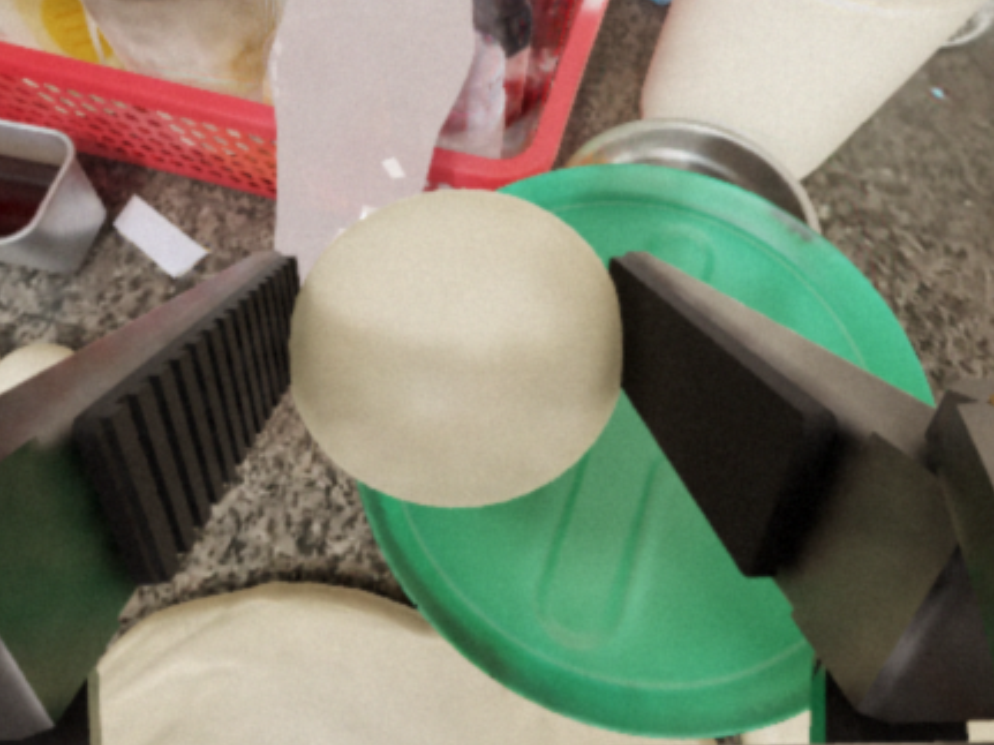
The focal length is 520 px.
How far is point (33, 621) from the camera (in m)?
0.040
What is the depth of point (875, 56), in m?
0.286
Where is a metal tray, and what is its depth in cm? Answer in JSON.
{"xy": [14, 190], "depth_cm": 37.8}
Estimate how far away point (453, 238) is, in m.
0.085
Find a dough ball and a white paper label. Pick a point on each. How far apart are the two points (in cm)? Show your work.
Dough ball: pixel (499, 294), depth ≈ 8.2 cm
White paper label: pixel (155, 229), depth ≈ 38.7 cm
Offset in the image plane ≈ 25.9 cm
Depth offset = 38.7 - 8.2 = 30.5 cm
Straight-line distance = sqrt(offset in the image plane^2 + depth offset^2) = sqrt(25.9^2 + 30.5^2) = 40.0 cm
